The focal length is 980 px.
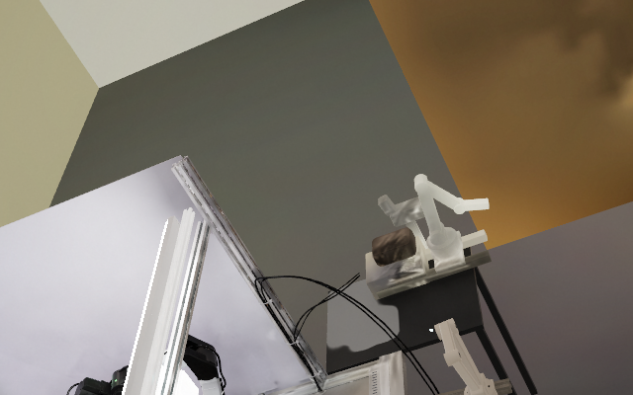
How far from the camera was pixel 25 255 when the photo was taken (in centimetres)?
289.1

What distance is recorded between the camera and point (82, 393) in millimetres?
2799

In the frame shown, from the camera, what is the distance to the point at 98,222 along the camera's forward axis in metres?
2.810

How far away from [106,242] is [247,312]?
482 mm

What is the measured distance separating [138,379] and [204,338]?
34.93 inches

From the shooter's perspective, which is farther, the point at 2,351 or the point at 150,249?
the point at 2,351

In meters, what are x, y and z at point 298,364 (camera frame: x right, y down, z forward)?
(-0.058, 0.536, 3.129)

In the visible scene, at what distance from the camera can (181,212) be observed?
2780 millimetres

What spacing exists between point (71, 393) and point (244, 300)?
73.0 centimetres

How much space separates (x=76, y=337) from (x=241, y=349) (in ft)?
1.710

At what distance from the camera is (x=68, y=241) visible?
9.367ft

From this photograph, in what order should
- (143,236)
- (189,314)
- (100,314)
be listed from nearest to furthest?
1. (189,314)
2. (143,236)
3. (100,314)

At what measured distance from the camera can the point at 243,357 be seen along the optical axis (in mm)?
3119

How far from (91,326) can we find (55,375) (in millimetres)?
267

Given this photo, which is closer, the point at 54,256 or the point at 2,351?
the point at 54,256

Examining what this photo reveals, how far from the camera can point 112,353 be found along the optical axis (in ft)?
10.246

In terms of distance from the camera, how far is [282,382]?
3.181 metres

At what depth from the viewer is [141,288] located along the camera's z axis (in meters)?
2.957

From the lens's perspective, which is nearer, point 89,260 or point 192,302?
point 192,302

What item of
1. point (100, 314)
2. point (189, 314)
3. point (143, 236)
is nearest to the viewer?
point (189, 314)

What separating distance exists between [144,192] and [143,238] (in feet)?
0.553

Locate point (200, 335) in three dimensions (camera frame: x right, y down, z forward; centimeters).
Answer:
(-36.4, 43.2, 306.5)

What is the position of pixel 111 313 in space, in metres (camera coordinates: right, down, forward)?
(-0.633, 0.359, 3.021)
